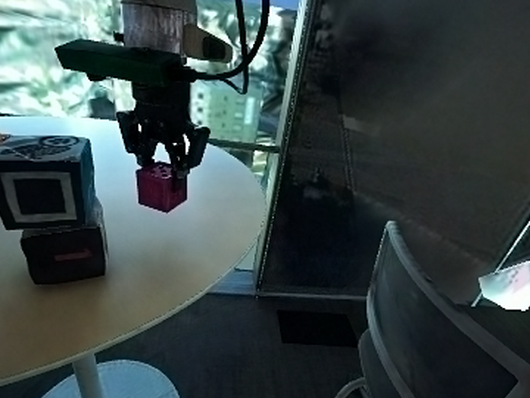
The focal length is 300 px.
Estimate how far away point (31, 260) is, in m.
0.336
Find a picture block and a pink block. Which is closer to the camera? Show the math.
Picture block: at (62, 165), depth ≈ 29.9 cm
Pink block: at (152, 187), depth ≈ 44.0 cm
Compare the depths: 29.9 < 44.0
Closer: picture block
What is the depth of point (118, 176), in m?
0.645
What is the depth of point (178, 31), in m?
0.342
